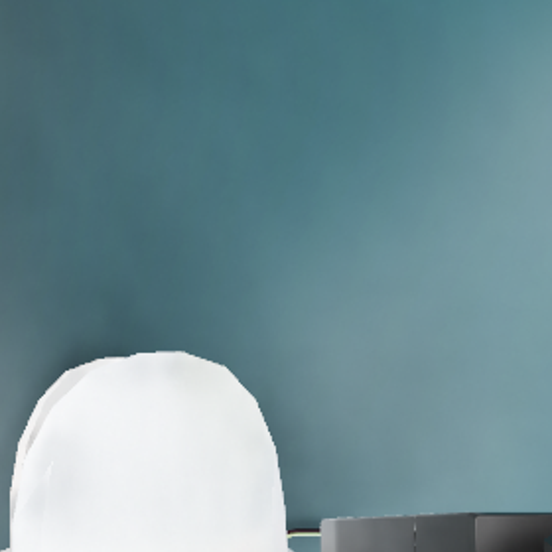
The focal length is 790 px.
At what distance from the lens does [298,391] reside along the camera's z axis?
11.09 inches

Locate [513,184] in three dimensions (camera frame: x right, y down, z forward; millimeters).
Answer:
(78, -32, 281)

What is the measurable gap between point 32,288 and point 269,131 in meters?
0.105

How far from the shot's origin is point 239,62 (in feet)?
0.938

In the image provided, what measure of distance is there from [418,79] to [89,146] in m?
0.120

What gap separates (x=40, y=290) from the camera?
0.286 metres

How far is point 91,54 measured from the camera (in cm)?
28.8

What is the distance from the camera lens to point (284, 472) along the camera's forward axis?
0.281 meters

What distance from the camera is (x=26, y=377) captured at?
0.286 metres

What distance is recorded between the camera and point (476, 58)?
28.3cm

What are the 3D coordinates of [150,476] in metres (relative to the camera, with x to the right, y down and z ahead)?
(-0.031, 0.049, 0.198)

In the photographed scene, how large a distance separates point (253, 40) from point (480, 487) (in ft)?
0.555

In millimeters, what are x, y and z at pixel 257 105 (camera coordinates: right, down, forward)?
(-7, -62, 285)

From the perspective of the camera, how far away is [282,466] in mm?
281

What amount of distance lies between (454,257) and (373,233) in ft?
0.089

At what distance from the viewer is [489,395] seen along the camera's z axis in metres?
0.279
